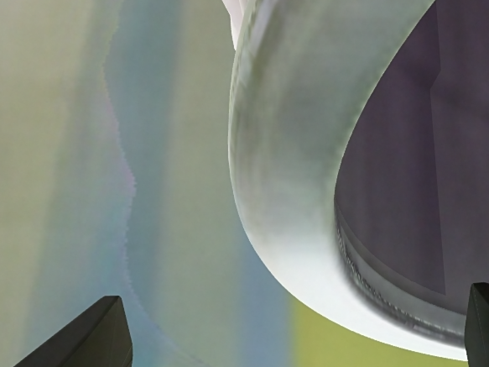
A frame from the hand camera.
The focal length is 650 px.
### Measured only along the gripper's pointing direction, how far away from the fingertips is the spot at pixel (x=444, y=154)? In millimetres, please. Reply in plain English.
To be level with the spot at pixel (x=444, y=154), the gripper must still advance 89 mm.

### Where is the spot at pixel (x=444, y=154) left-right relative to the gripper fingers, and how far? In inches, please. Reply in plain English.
The lateral shift required before the jaws line up with the spot at pixel (x=444, y=154) is 1.8 in to the right.

